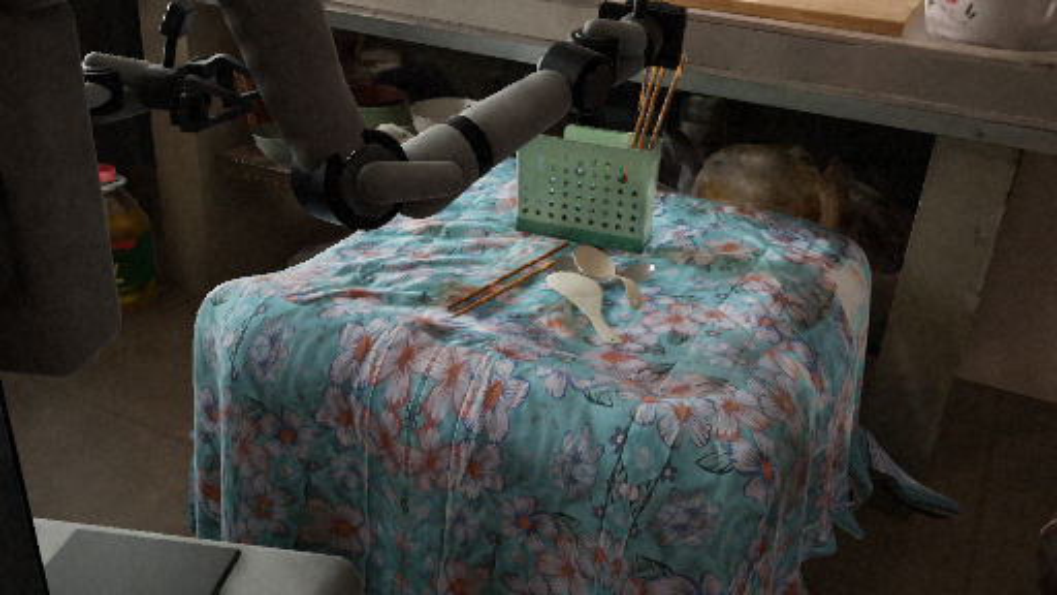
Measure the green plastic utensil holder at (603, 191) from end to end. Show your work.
True span ≈ 19.4 cm
Opposite edges: (516, 169), (656, 189)
Span in the image = sqrt((656 - 516)^2 + (189 - 169)^2) = 141 px
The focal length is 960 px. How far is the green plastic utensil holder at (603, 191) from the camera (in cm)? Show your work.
Depth = focal length * true span / span in the image = 960 * 19.4 / 141 = 132.1 cm
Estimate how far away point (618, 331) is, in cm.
110.9
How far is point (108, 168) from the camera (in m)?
1.952
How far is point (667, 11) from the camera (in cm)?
109.4
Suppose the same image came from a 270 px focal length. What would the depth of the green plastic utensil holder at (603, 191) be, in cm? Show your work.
Depth = focal length * true span / span in the image = 270 * 19.4 / 141 = 37.1 cm
